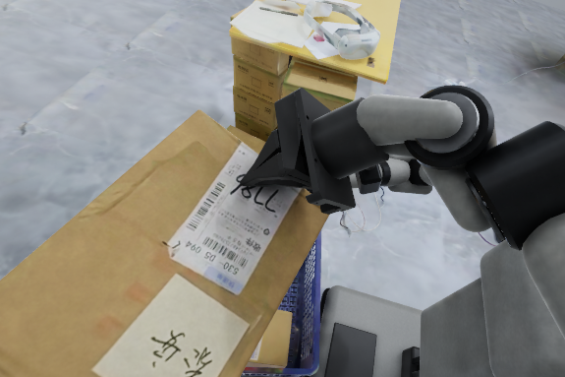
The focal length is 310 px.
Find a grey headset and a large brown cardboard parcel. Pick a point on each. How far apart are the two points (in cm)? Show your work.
Grey headset: at (367, 39), depth ≈ 101.3 cm
Large brown cardboard parcel: at (170, 265), depth ≈ 26.5 cm
Offset across the image ≈ 57.4 cm
Depth offset = 101.3 - 26.5 = 74.8 cm
Distance = √(offset across the image² + depth offset²) = √(57.4² + 74.8²) = 94.3 cm
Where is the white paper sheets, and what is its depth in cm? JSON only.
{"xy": [252, 17], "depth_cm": 109.2}
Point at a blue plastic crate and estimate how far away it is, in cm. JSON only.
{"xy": [294, 369], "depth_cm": 87.9}
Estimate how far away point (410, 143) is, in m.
0.21
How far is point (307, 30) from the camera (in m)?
1.12
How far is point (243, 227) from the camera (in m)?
0.30
